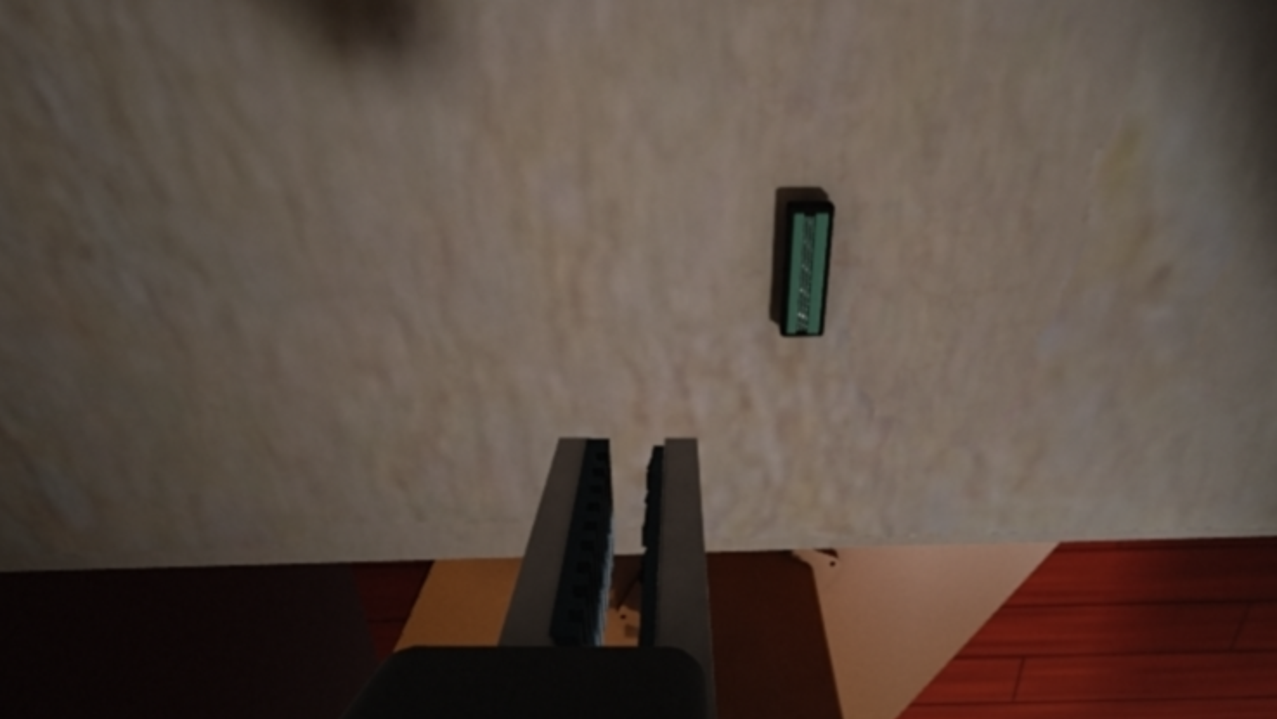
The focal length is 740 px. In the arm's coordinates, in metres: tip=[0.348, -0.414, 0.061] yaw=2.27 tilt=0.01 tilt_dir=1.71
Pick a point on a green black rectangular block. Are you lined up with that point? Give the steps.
Green black rectangular block: pixel (808, 224)
Where the gripper would land: (648, 292)
Error right in the image ≈ 0.043 m
Error up in the image ≈ 0.023 m
Image right, in the arm's axes = (cos(yaw), sin(yaw)) = (cos(2.27), sin(2.27)) = (-0.644, 0.765)
Image up, in the arm's axes = (-sin(yaw), cos(yaw)) = (-0.765, -0.644)
Move = error right * image right + error up * image up = 0.043 * (-0.644, 0.765) + 0.023 * (-0.765, -0.644) = (-0.045, 0.018) m
Goal = tip + move = (0.348, -0.414) + (-0.045, 0.018) = (0.303, -0.396) m
Distance to move = sqrt((-0.045)^2 + 0.018^2) = 0.048 m
Lined up (within 0.02 m)? 0.048 >= 0.02, so no
